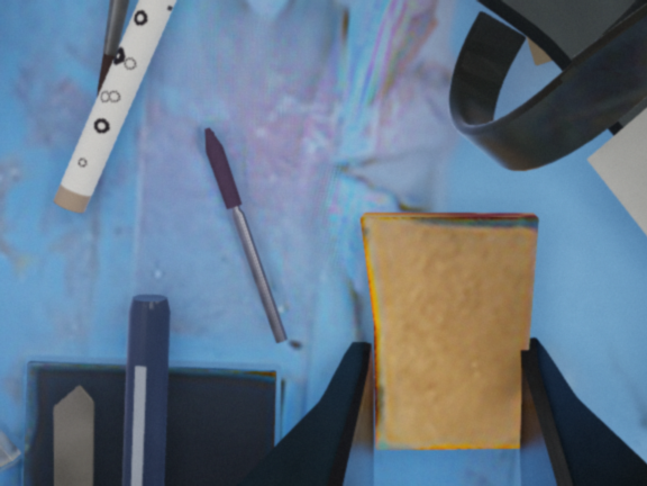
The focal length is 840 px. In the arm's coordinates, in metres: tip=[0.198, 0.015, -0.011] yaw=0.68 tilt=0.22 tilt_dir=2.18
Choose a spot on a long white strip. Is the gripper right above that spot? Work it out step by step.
Long white strip: pixel (99, 122)
Going straight down, the gripper lands at: (447, 382)
Gap right in the picture ≈ -0.079 m
Gap up in the picture ≈ 0.064 m
Picture right, in the arm's axes = (cos(yaw), sin(yaw)) = (cos(0.68), sin(0.68)) = (0.778, 0.629)
Picture up, in the arm's axes = (-sin(yaw), cos(yaw)) = (-0.629, 0.778)
Move = gap right * picture right + gap up * picture up = -0.079 * (0.778, 0.629) + 0.064 * (-0.629, 0.778) = (-0.102, 0.000) m
New position = tip + move = (0.198, 0.015) + (-0.102, 0.000) = (0.096, 0.015) m
Distance to move = sqrt((-0.102)^2 + 0.000^2) = 0.102 m
Lined up (within 0.02 m)? 0.102 >= 0.02, so no
